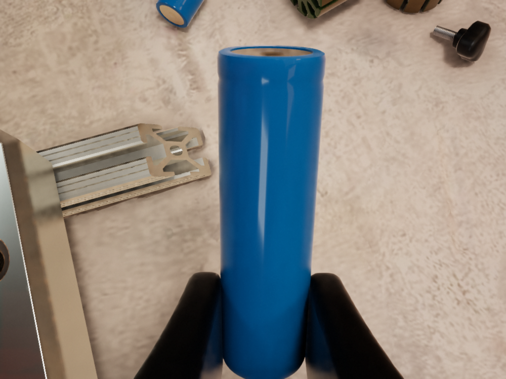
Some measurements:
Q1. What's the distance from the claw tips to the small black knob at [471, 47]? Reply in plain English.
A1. Looks like 0.187 m.

